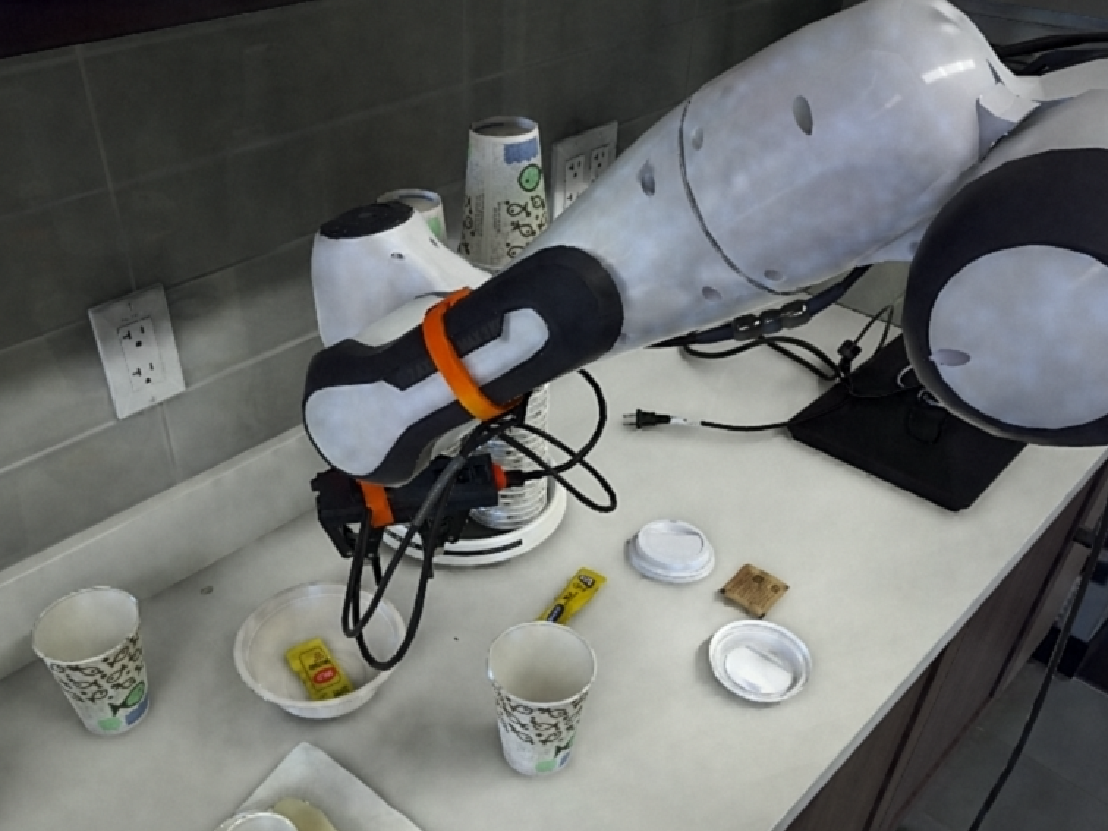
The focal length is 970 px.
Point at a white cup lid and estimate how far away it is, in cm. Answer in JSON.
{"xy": [663, 562], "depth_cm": 101.1}
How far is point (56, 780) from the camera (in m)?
0.829
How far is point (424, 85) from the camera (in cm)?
97.9
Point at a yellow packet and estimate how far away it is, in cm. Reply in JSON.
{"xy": [579, 582], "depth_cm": 100.7}
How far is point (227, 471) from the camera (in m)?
1.001
